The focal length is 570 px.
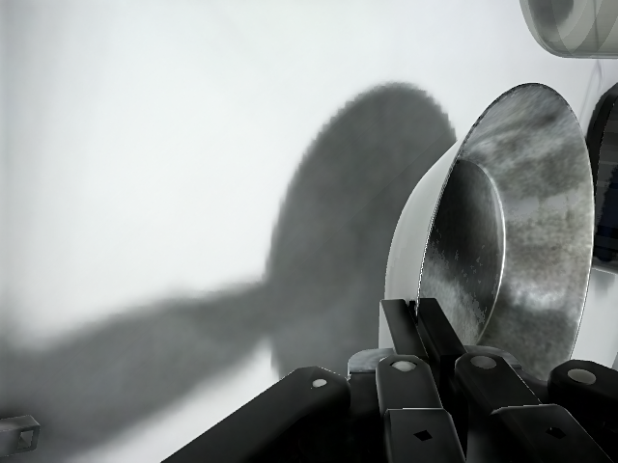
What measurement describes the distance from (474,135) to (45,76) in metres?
0.137

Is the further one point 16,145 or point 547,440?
point 16,145

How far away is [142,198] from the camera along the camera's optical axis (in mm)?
150

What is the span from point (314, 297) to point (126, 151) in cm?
9.5

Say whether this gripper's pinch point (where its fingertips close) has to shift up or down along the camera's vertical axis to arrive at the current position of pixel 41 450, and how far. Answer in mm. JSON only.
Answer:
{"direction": "down", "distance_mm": 27}

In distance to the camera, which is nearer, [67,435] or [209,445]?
[209,445]

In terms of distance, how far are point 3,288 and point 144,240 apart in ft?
0.120

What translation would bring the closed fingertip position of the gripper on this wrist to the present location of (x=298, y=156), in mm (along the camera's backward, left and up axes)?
(-23, 32, 54)

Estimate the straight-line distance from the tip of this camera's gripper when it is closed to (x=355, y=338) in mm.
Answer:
73

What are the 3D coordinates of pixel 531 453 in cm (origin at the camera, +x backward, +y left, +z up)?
(-8.8, -3.4, -3.4)

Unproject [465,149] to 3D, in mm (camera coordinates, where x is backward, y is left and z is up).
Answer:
(-208, -57, 30)

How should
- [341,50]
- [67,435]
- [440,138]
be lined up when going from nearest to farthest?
1. [67,435]
2. [341,50]
3. [440,138]

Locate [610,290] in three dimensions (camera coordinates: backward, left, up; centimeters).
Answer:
(-54.7, -29.1, -5.7)

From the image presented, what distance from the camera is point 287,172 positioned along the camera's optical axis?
18.8cm

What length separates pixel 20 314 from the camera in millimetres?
133

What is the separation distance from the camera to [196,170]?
0.161 m

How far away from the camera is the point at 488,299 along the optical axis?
0.242m

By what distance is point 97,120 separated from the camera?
13.7cm

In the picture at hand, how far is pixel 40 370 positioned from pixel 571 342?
0.205 metres

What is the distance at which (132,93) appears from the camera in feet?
0.467

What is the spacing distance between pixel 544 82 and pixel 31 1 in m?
0.287

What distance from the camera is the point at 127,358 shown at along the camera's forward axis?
0.157m

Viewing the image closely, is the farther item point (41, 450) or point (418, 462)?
point (41, 450)

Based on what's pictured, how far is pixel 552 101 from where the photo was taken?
7.95 inches

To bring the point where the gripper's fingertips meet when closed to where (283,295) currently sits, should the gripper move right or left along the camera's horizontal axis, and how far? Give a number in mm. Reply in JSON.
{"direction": "left", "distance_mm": 38}

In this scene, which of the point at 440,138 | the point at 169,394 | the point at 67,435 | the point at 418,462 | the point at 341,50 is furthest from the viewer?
the point at 440,138

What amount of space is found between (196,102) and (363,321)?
0.124 metres
